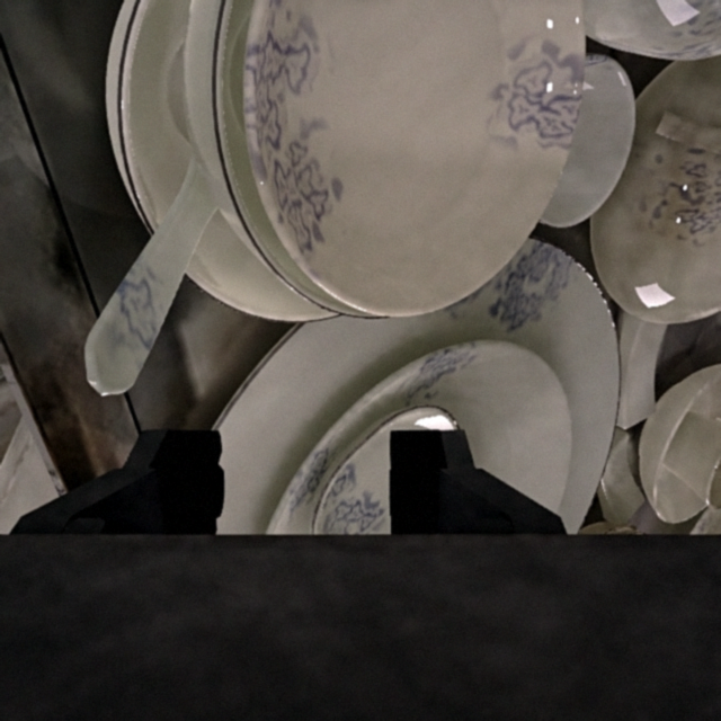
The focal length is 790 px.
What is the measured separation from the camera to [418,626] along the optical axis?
0.09 metres

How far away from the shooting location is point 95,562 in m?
0.10

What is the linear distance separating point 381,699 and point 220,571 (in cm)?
2.8

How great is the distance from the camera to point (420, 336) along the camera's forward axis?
334 millimetres

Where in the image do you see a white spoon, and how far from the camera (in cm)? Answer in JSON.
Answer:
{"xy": [165, 251], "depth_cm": 18.7}

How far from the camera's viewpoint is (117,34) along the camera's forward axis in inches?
7.29

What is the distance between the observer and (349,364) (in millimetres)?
311

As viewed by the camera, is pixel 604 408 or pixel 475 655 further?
pixel 604 408

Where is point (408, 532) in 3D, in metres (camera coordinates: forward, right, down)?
(0.145, 0.009, 0.031)

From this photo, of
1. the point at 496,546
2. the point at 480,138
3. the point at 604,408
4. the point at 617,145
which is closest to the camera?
the point at 496,546

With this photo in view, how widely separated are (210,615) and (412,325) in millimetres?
240

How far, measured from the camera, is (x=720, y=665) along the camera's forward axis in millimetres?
85

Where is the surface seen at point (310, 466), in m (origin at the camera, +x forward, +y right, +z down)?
(0.305, -0.019, 0.041)

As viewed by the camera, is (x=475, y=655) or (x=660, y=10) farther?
(x=660, y=10)

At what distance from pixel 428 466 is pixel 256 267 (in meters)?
0.13

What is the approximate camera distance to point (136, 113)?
0.743 feet

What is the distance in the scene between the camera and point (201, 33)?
0.17 metres

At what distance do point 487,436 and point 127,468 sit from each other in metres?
0.27
